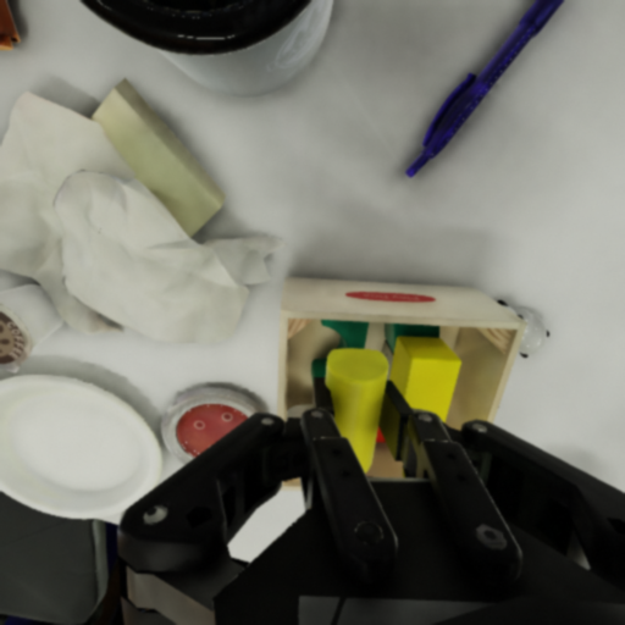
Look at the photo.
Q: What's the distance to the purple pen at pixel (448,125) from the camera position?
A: 18.0 cm
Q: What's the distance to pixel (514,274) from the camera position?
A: 22.7 cm
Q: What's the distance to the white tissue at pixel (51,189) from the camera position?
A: 18.8 cm
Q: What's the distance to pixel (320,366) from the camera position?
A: 23.5 cm
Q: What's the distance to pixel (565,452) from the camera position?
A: 29.5 cm
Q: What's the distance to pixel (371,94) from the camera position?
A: 18.4 cm
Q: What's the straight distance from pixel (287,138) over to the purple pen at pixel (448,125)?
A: 9.1 cm
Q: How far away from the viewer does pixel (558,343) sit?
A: 25.0 cm
